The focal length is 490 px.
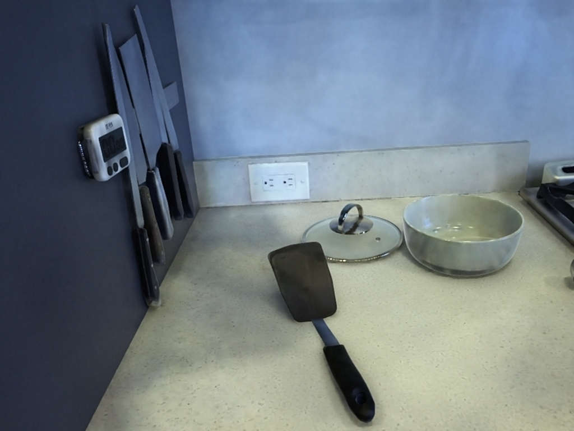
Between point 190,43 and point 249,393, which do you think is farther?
point 190,43

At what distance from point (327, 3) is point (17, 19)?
60.1 centimetres

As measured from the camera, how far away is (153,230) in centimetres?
69.6

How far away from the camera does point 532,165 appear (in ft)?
3.30

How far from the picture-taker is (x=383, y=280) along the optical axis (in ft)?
2.42

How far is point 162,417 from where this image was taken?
0.52 meters

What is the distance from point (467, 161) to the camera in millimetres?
983

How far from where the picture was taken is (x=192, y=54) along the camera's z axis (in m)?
0.94

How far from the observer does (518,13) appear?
2.919 feet

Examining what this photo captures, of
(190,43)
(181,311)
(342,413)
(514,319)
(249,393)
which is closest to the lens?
(342,413)

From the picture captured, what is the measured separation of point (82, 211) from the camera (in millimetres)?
525

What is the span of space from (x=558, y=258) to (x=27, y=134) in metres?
0.74

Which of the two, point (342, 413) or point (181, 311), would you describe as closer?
point (342, 413)

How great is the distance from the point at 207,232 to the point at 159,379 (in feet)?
1.28

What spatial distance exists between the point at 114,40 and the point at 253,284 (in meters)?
0.39

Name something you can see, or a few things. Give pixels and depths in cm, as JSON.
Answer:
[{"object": "black spatula", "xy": [297, 278], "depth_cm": 69.2}, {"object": "glass pot lid", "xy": [352, 242], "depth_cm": 81.4}, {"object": "carving knife", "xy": [172, 198], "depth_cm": 80.4}, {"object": "cleaver", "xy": [132, 47], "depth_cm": 65.9}, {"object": "grey bowl", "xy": [477, 220], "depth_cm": 83.7}, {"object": "kitchen timer", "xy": [102, 160], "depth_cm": 53.2}]

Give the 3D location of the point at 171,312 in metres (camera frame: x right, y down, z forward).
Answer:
(-0.164, 0.137, 0.700)

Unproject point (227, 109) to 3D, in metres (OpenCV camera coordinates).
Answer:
(-0.117, -0.210, 0.977)
